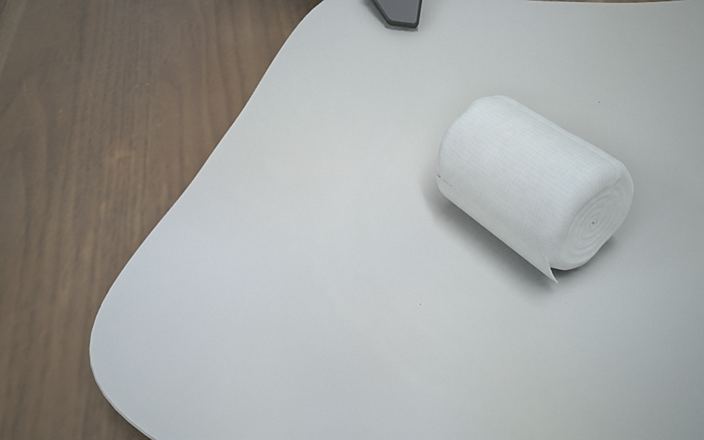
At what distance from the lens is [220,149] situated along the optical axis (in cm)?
23.4

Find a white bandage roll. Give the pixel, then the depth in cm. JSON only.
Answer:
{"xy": [486, 149], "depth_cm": 18.4}

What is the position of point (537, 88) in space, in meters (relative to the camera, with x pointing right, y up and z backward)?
(0.068, 0.048, -0.247)

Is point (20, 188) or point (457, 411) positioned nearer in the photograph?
point (457, 411)

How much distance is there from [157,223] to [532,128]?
134 mm

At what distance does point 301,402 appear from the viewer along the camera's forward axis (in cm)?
16.9

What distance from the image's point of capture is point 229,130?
9.45 inches

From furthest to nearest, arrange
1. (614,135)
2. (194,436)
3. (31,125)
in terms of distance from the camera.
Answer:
(31,125) > (614,135) > (194,436)

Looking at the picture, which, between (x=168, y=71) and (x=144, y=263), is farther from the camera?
(x=168, y=71)

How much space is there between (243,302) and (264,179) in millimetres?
52

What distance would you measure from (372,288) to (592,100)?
108 millimetres

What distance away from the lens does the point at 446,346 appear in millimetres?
180

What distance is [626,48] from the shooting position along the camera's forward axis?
0.805 feet

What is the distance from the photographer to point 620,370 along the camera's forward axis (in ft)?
0.55

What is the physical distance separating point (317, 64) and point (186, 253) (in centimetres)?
9.8

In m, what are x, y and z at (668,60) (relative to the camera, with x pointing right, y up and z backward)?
(0.111, 0.056, -0.236)

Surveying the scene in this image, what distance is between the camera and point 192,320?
0.609ft

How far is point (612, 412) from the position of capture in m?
0.16
